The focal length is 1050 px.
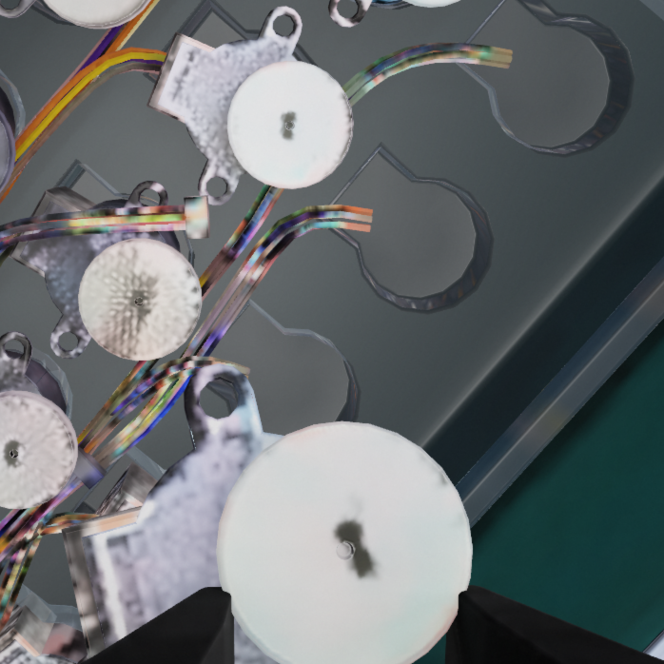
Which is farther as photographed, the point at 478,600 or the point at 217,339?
the point at 217,339

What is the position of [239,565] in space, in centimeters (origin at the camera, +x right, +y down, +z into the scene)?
(-0.8, 2.0, 8.9)

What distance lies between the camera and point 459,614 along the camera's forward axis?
0.292ft

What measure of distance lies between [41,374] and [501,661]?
0.148m

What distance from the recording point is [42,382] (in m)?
0.202

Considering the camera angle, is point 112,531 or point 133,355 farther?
point 133,355

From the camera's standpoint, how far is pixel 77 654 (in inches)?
8.36

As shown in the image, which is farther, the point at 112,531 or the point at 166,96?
the point at 166,96

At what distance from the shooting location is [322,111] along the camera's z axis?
18.1cm

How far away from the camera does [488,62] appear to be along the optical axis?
19.5 cm

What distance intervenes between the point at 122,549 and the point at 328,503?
2.2 centimetres

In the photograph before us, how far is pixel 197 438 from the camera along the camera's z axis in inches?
3.92

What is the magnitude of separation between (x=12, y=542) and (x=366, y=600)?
0.136 m

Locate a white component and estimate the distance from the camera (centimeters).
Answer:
(343, 534), 9.0 centimeters

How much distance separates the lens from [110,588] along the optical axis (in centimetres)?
9.8

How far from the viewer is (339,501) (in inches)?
3.55

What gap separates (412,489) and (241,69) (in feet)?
0.383

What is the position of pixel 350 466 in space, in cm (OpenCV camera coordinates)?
(0.2, 1.2, 9.1)
